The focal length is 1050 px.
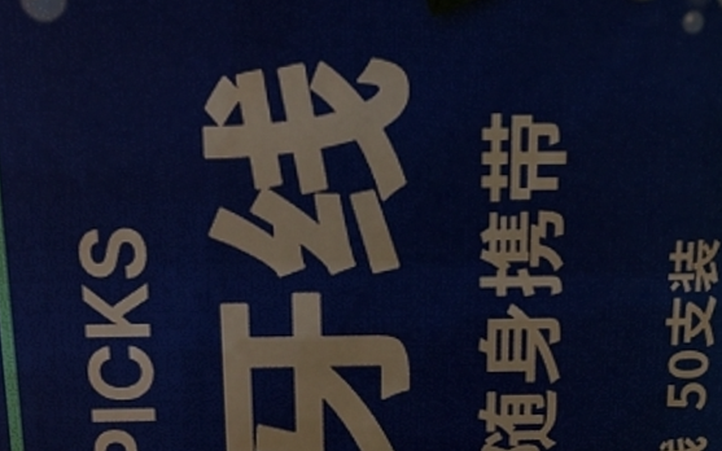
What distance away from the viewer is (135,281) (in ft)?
0.189

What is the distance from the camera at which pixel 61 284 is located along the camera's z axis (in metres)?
0.058

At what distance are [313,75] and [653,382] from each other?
26mm

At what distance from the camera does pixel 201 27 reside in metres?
0.054

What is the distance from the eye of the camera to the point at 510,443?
60mm

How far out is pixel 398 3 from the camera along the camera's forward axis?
54 mm

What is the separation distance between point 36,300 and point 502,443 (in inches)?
1.07

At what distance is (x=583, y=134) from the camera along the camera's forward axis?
55mm

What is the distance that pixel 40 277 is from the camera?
0.058m

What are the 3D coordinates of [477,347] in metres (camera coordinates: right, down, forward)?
(0.007, 0.007, 0.059)

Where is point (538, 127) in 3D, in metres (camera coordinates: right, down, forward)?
(0.009, -0.005, 0.055)

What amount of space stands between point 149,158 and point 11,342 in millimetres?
13

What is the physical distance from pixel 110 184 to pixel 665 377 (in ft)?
0.107

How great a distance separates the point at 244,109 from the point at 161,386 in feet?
0.054

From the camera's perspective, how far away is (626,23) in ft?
0.177

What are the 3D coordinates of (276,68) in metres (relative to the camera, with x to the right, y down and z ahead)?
(-0.004, -0.008, 0.055)

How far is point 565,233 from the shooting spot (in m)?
0.057

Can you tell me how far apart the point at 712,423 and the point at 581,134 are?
0.019m
